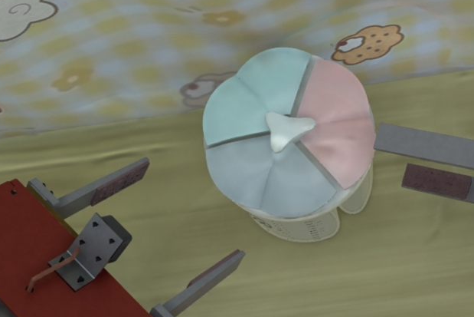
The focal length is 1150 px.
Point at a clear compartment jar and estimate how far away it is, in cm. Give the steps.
Position in the image: (283, 132)
Edge pixels: (232, 201), (361, 83)
Apparent span = sqrt((361 - 232)^2 + (201 - 83)^2) = 175 px
Physical span: about 13.7 cm
Depth = focal length * physical span / apparent span = 1150 * 13.7 / 175 = 90.0 cm
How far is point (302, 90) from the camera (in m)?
0.92
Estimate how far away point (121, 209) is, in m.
1.05
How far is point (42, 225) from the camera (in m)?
0.77
